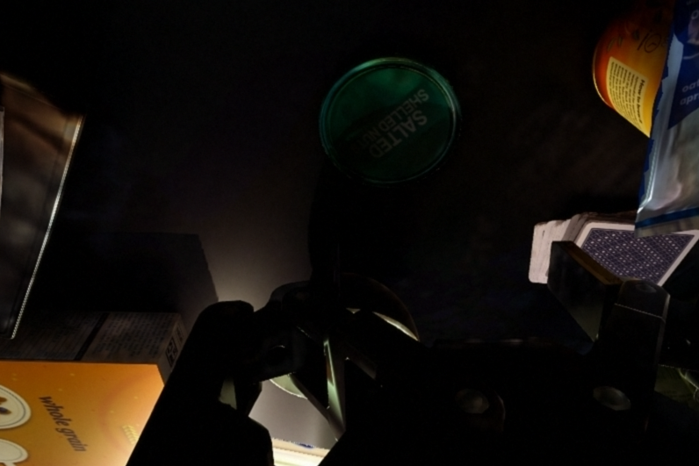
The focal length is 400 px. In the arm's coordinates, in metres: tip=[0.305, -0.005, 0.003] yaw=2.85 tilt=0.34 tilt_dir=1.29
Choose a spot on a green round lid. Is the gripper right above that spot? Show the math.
Green round lid: at (392, 141)
Spot straight below the gripper: (415, 146)
Gap right in the picture ≈ -0.015 m
Gap up in the picture ≈ 0.004 m
Picture right, in the arm's axes = (cos(yaw), sin(yaw)) = (cos(2.85), sin(2.85)) = (-0.958, 0.287)
Picture up, in the arm's axes = (-sin(yaw), cos(yaw)) = (-0.287, -0.958)
Move = gap right × picture right + gap up × picture up = -0.015 × (-0.958, 0.287) + 0.004 × (-0.287, -0.958) = (0.013, -0.008) m
Target = tip + move = (0.305, -0.005) + (0.013, -0.008) = (0.318, -0.013) m
Length of the move = √(0.013² + (-0.008)²) = 0.015 m
Lined up (within 0.02 m)? 0.015 < 0.02, so yes
